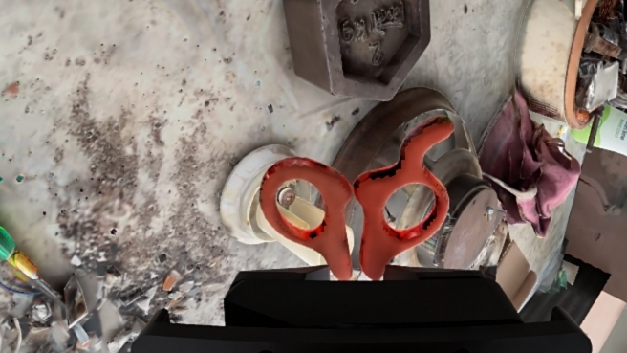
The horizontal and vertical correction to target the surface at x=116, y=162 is 13.0 centimetres left and 4.0 centimetres up.
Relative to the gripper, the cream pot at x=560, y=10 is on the right.
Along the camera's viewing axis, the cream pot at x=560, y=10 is 47.8 centimetres out.
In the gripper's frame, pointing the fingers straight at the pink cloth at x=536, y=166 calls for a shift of 21.7 centimetres right and 2.1 centimetres down.
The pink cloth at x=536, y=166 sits 41.1 centimetres from the gripper's fingertips.
